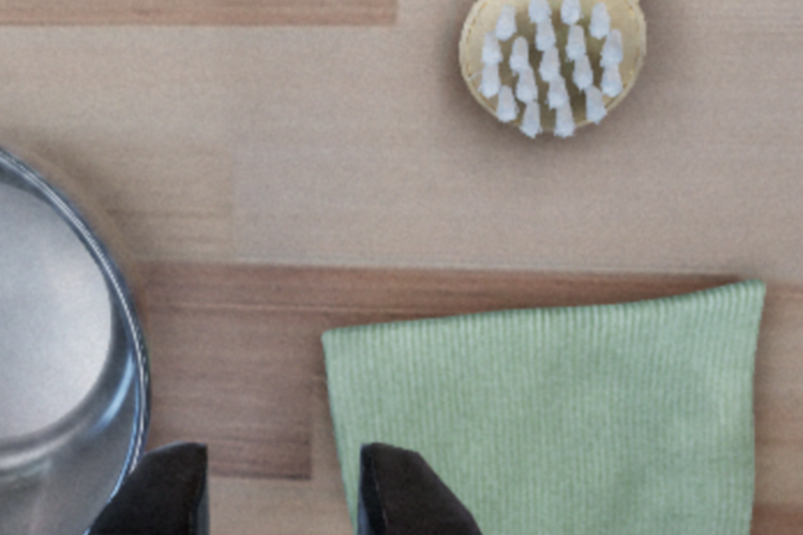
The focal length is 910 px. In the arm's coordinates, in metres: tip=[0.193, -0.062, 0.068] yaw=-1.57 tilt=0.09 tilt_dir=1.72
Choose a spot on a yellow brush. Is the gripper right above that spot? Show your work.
Yellow brush: at (543, 68)
Spot straight below the gripper: (309, 375)
Gap right in the image ≈ 0.051 m
Gap up in the image ≈ 0.080 m
Image right, in the arm's axes = (cos(yaw), sin(yaw)) = (cos(-1.57), sin(-1.57)) = (0.001, -1.000)
Image up, in the arm's axes = (-sin(yaw), cos(yaw)) = (1.000, 0.001)
Move = gap right × image right + gap up × image up = 0.051 × (0.001, -1.000) + 0.080 × (1.000, 0.001) = (0.080, -0.051) m
New position = tip + move = (0.193, -0.062) + (0.080, -0.051) = (0.273, -0.113) m
Distance to move = √(0.080² + (-0.051)²) = 0.095 m
Lined up (within 0.02 m)? 0.095 ≥ 0.02, so no
